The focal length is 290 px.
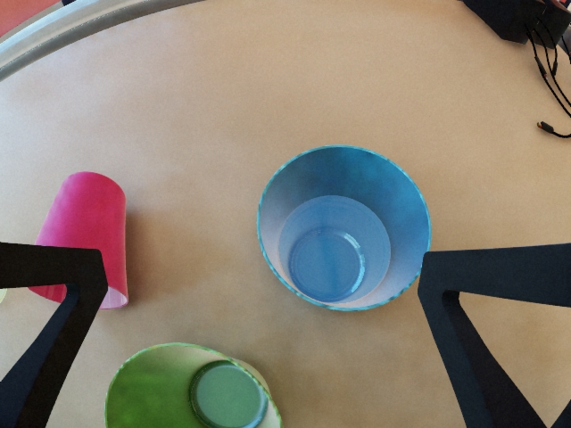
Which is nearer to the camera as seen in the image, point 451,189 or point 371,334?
point 371,334

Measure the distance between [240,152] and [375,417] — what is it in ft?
0.752

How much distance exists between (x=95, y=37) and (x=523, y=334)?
26.89 inches

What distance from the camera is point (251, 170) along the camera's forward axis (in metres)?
0.233

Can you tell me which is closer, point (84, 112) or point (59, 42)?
point (84, 112)

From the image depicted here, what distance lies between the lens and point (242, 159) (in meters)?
0.238

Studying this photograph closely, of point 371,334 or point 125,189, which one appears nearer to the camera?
point 371,334

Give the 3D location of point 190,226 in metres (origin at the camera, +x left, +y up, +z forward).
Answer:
(0.072, -0.010, 0.214)

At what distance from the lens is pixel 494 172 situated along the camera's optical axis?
230 millimetres

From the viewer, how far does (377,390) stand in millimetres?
164

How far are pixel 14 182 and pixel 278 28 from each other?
1.257ft

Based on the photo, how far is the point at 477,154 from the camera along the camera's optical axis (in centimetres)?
23.8

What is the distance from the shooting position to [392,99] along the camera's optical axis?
0.872ft

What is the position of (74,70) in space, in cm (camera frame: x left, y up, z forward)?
(31.5, 21.4, 31.9)

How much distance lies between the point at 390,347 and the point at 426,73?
0.292 meters

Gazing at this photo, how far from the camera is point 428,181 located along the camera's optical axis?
22.6 cm

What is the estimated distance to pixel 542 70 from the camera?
0.292 metres
